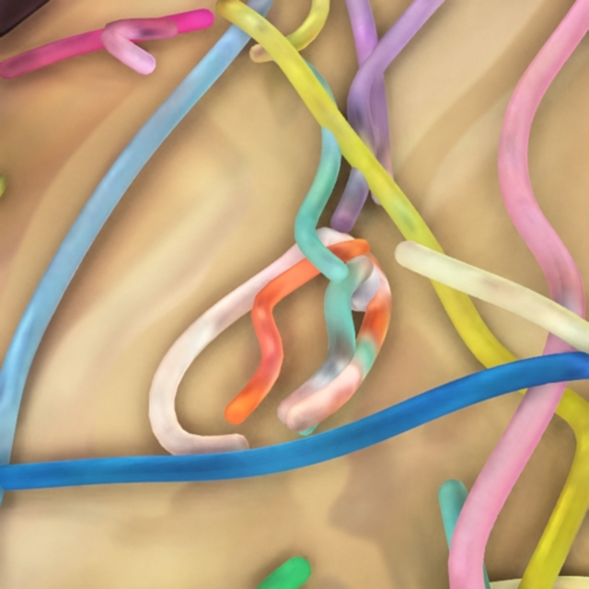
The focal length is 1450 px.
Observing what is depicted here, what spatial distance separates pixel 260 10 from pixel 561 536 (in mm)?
192

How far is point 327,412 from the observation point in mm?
342

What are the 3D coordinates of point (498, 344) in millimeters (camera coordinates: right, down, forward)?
(51, 13, 365)

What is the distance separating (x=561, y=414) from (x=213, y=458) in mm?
84

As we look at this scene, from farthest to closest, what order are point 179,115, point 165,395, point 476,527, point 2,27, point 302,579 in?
point 2,27 → point 179,115 → point 165,395 → point 302,579 → point 476,527

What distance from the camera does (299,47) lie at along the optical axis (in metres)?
0.43

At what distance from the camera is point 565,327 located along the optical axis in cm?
31.9

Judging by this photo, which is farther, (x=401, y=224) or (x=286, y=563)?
(x=401, y=224)

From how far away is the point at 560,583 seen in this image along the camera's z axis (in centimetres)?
32.7

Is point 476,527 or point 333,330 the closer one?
point 476,527

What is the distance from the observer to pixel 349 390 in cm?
34.6

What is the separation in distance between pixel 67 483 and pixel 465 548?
10.2 centimetres

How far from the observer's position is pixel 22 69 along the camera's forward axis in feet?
1.45

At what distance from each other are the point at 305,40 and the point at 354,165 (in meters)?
0.06

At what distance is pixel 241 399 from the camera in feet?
1.15

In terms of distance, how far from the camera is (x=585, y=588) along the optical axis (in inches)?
12.84

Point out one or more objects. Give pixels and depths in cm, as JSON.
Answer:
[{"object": "lavender pipe cleaner", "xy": [363, 108], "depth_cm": 40.9}, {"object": "pink curved strand", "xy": [538, 241], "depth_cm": 34.7}, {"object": "blue pipe cleaner", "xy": [220, 465], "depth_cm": 34.0}, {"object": "magenta-pink strand", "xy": [18, 64], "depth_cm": 44.1}, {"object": "long cream pipe cleaner", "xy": [494, 291], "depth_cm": 32.7}]

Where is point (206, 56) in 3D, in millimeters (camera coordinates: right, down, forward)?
(-26, -69, 421)
